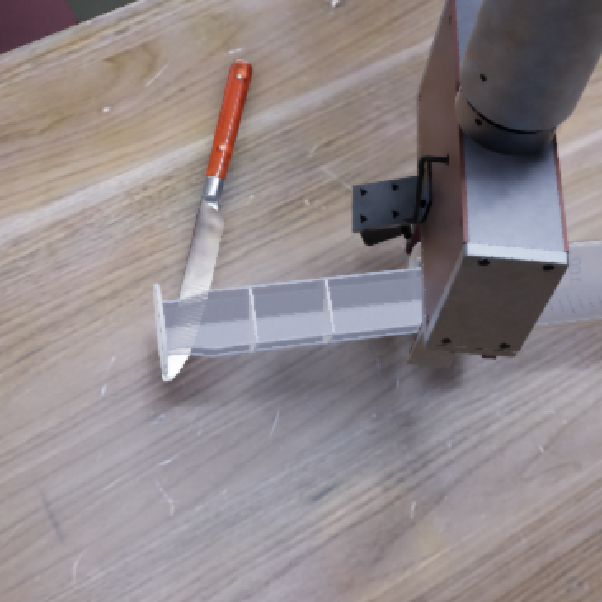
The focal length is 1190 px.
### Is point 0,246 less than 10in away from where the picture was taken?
No.

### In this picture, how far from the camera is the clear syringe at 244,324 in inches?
25.2in.

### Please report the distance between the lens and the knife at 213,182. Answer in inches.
28.0in.

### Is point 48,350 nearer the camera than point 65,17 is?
Yes.

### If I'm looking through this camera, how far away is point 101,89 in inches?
29.0in.

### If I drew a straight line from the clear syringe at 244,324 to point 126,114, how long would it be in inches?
6.9in.

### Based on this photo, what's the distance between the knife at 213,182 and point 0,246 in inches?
5.1in.

